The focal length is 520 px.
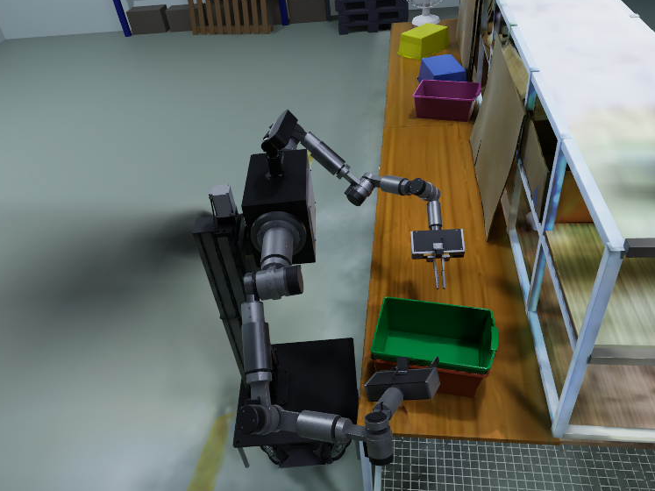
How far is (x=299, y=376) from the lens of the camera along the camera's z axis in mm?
2245

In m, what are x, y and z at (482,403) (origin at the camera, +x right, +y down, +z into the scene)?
(0.442, 0.450, 1.483)

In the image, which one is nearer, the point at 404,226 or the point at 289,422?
the point at 289,422

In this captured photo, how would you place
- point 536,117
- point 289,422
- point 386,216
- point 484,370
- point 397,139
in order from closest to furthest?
1. point 289,422
2. point 484,370
3. point 536,117
4. point 386,216
5. point 397,139

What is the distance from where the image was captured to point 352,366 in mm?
2258

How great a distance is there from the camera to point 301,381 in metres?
2.222

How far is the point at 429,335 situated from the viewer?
1648 millimetres

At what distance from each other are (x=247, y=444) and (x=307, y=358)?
1.498 feet

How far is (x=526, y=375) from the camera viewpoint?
1539 millimetres

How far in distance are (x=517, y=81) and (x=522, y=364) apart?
3.188 feet

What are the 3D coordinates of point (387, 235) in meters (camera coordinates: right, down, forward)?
(0.242, -0.041, 2.115)

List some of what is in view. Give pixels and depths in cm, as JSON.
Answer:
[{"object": "green plastic bin", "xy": [459, 326], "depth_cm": 159.5}, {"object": "pink plastic bin", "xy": [464, 93], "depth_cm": 288.6}, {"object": "cardboard sheet", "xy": [495, 167], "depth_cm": 201.8}]

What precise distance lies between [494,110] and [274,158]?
3.609 ft

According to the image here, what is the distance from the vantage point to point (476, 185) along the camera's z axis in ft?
7.617

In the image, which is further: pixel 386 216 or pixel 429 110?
pixel 429 110

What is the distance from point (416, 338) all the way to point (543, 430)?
436mm

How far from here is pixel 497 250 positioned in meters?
1.977

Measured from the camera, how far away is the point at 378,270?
77.12 inches
